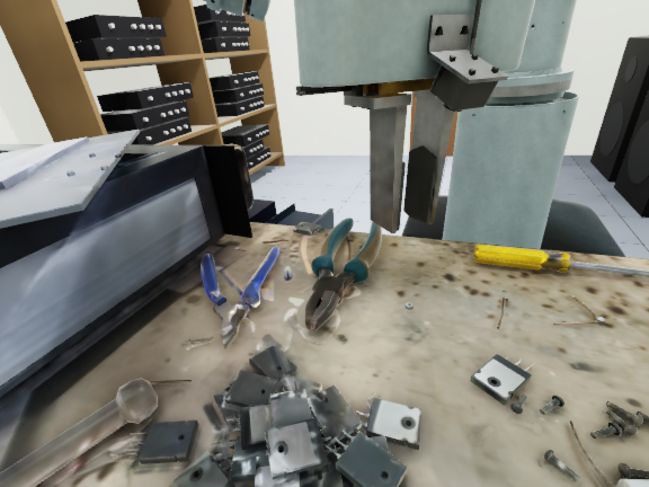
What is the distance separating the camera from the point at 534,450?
168 mm

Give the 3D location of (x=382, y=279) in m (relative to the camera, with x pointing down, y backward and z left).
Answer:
(0.031, -0.297, -0.049)

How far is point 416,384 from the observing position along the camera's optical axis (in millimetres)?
203

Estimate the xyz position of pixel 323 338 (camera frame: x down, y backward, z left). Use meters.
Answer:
(0.068, -0.239, 0.002)

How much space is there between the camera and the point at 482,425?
0.180 meters

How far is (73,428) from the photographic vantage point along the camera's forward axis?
0.167 metres

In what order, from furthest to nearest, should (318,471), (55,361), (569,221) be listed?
(569,221) → (55,361) → (318,471)

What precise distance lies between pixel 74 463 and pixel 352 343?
0.173 m

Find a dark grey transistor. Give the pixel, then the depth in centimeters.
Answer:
(363, 466), 15.5 centimeters

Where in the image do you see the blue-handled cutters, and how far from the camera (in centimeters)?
[237, 315], 25.8 centimeters

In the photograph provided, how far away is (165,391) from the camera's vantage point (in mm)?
207

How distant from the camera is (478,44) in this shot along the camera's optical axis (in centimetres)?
20.8

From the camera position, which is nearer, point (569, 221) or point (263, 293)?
point (263, 293)

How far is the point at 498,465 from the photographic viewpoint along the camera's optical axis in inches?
6.42

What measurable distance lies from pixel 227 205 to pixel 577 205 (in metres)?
1.190

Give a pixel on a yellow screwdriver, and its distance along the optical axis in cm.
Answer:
[566,263], 27.7 cm

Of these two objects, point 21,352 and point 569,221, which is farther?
point 569,221

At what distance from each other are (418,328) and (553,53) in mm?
475

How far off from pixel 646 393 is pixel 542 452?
0.074m

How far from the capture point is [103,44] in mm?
1569
